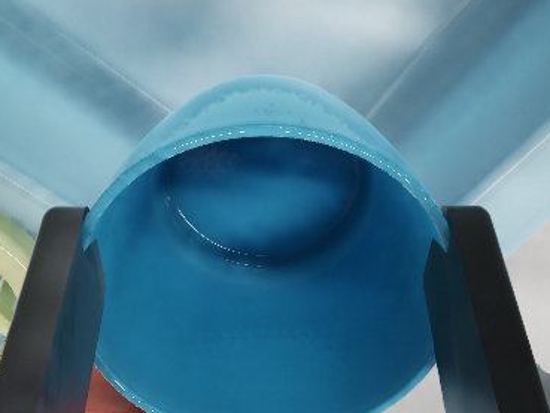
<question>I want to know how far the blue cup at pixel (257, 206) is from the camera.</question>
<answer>The estimated depth of the blue cup at pixel (257, 206) from the camera is 0.149 metres.</answer>
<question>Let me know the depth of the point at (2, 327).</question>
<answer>The point at (2, 327) has a depth from the camera of 0.177 metres.</answer>
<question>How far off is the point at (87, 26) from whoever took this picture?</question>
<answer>The estimated depth of the point at (87, 26) from the camera is 0.204 metres.</answer>
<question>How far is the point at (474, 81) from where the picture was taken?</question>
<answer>The estimated depth of the point at (474, 81) from the camera is 0.196 metres.</answer>
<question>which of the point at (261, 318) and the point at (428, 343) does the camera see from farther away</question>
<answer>From the camera's viewpoint, the farther of the point at (261, 318) and the point at (428, 343) is the point at (261, 318).</answer>
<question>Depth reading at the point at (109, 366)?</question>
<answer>The point at (109, 366) has a depth from the camera of 0.119 metres.</answer>
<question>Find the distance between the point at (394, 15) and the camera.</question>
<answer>The point at (394, 15) sits 0.204 metres from the camera.</answer>
